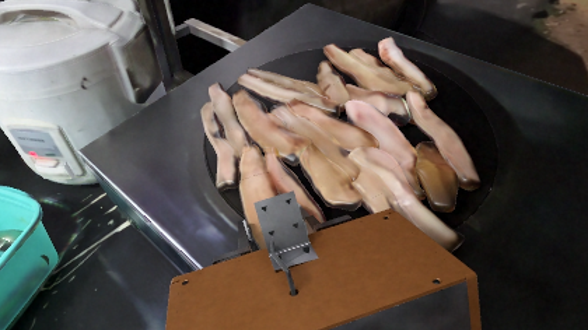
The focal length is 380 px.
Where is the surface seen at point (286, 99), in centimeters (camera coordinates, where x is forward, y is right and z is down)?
(44.3, -1.0, -7.7)

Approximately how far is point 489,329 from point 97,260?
1.395ft

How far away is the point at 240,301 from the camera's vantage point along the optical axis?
204 millimetres

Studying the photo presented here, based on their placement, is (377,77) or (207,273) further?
(377,77)

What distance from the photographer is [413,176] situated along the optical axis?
1.175 ft

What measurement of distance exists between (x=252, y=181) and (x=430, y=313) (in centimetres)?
21.2

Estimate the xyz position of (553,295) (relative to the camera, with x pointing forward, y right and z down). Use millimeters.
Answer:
(303, 197, 100)

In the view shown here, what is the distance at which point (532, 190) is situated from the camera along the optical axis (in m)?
0.365

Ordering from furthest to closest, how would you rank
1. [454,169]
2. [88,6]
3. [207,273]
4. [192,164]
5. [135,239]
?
[135,239]
[88,6]
[192,164]
[454,169]
[207,273]

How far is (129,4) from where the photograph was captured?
0.472 meters

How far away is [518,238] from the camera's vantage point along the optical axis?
334mm

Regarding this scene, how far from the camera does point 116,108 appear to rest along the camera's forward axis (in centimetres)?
46.4

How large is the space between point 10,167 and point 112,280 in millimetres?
296

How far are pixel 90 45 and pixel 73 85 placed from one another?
50 millimetres

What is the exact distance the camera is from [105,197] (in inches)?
20.77

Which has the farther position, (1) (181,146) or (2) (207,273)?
(1) (181,146)

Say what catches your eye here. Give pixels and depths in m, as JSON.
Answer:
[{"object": "meat strip", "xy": [324, 137], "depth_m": 0.396}]

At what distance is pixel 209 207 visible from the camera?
14.36 inches
